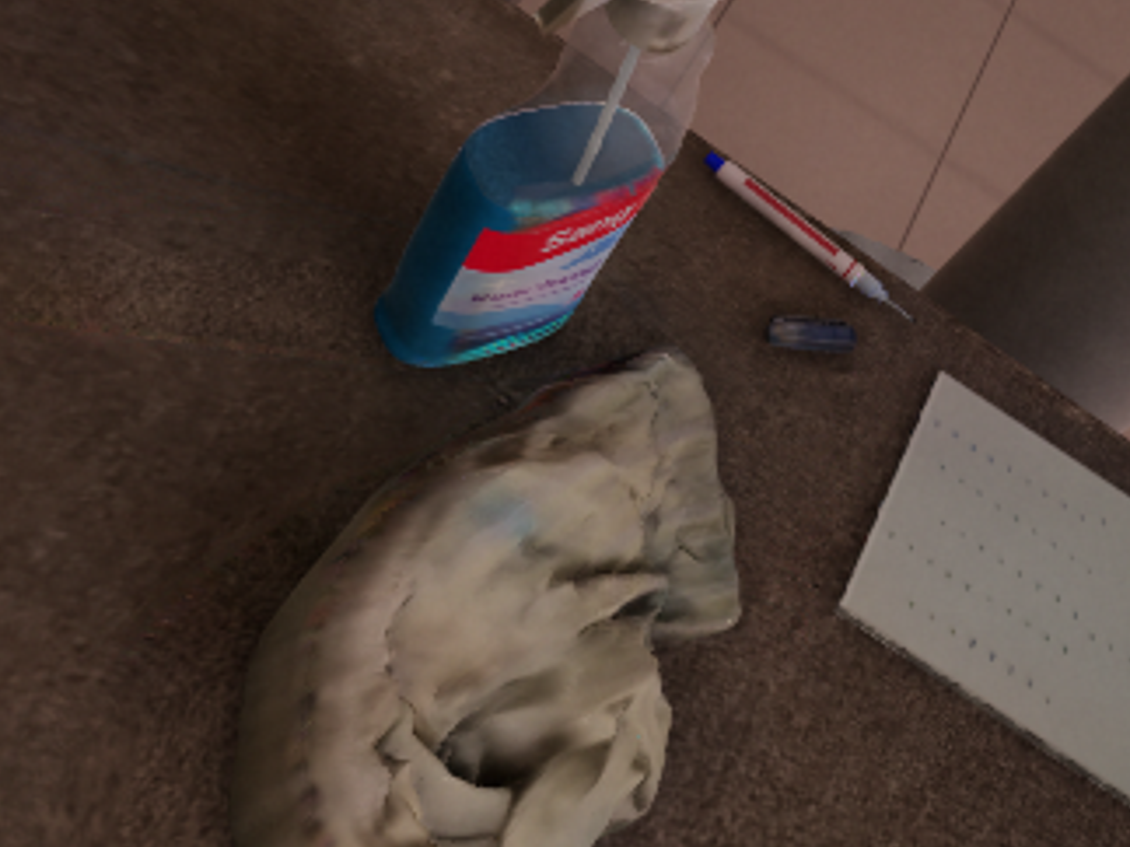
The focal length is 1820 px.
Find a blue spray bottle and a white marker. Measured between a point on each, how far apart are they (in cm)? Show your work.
Blue spray bottle: pixel (505, 204), depth ≈ 64.9 cm
White marker: pixel (739, 187), depth ≈ 85.8 cm
Offset across the image ≈ 9.1 cm
Depth offset = 85.8 − 64.9 = 20.9 cm
Total distance = √(offset across the image² + depth offset²) = √(9.1² + 20.9²) = 22.8 cm
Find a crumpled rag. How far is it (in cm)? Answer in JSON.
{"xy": [383, 670], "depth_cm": 60.7}
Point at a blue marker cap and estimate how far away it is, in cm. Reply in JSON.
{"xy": [837, 337], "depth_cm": 82.5}
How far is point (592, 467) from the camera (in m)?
0.69
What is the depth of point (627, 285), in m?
0.81
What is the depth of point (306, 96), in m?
0.80
